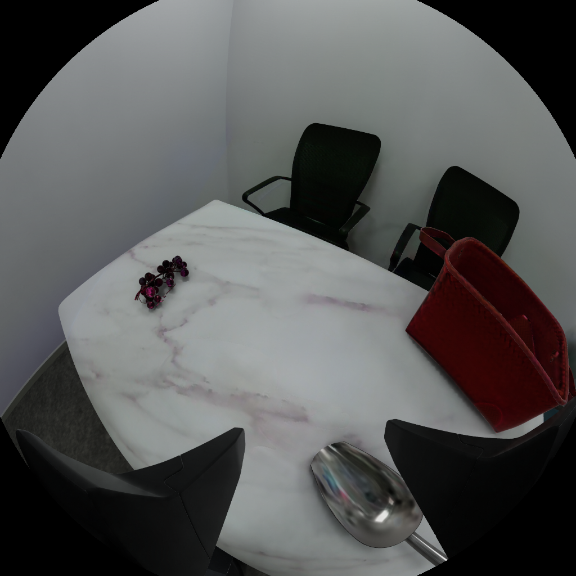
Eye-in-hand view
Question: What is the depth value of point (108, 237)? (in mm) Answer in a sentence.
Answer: Point (108, 237) sits 976 millimeters from the camera.

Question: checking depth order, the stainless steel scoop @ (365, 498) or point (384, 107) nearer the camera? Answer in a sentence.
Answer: Between the stainless steel scoop @ (365, 498) and point (384, 107), the lens is nearest to the stainless steel scoop @ (365, 498).

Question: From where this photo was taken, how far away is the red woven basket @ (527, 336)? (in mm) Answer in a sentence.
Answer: The estimated depth of the red woven basket @ (527, 336) from the camera is 277 millimeters.

